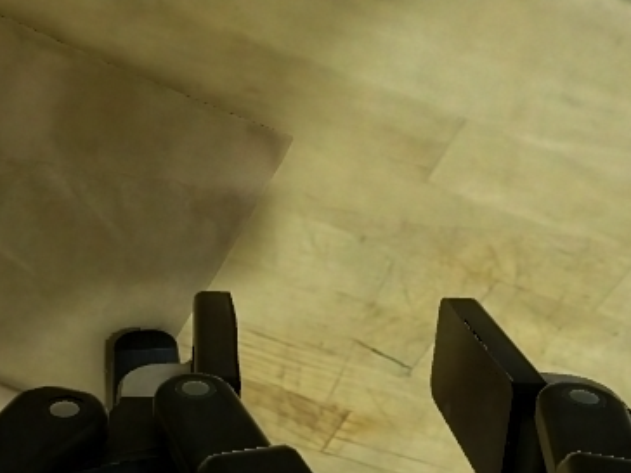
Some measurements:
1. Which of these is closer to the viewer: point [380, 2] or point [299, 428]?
Point [380, 2].
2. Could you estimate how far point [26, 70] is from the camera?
About 219 mm.
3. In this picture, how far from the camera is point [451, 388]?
About 166 mm.
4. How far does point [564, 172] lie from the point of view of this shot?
About 260 mm.
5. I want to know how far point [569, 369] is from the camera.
About 308 mm.
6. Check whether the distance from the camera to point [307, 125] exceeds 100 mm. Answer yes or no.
Yes.
